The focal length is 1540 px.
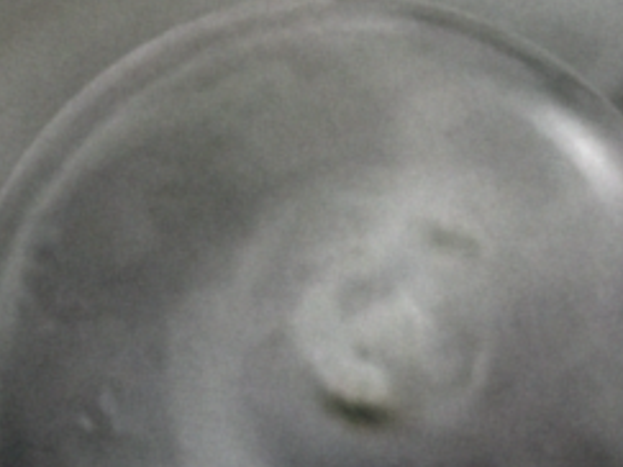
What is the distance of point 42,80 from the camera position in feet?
0.492

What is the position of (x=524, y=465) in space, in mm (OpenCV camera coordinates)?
(18, 19, 128)

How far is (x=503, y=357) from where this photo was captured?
5.07 inches

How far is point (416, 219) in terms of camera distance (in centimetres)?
13.0

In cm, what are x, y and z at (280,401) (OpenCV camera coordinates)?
(-0.2, 1.4, 12.9)

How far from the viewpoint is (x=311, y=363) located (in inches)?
5.08

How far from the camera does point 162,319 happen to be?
0.130 metres

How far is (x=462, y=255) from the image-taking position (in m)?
0.130

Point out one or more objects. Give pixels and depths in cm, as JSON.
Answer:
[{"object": "shiny silver round disc", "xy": [198, 275], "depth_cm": 13.0}]

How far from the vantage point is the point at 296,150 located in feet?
0.431

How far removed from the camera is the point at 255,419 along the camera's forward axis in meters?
0.129

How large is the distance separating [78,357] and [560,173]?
4.3cm
